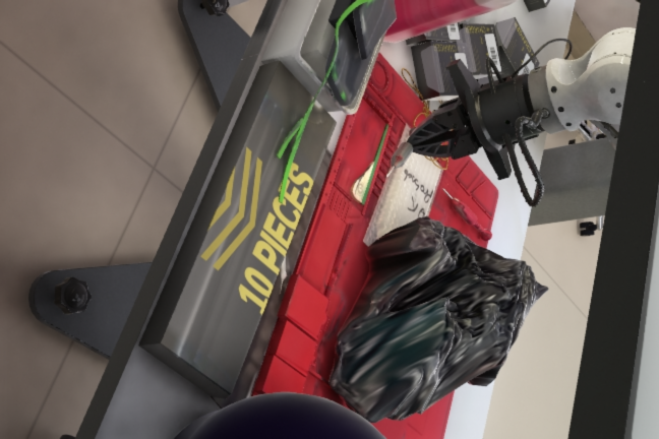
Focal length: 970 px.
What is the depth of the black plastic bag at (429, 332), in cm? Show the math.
Physical span: about 18.4 cm
Edge pixels: (356, 298), (501, 366)
Span in pixels = sqrt((501 - 356)^2 + (366 - 298)^2) = 160 px
Depth = focal length * physical span / span in pixels = 970 * 18.4 / 160 = 111.5 cm
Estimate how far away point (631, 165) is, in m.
0.65
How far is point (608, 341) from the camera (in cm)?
58.0
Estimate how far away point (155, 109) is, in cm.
202.1
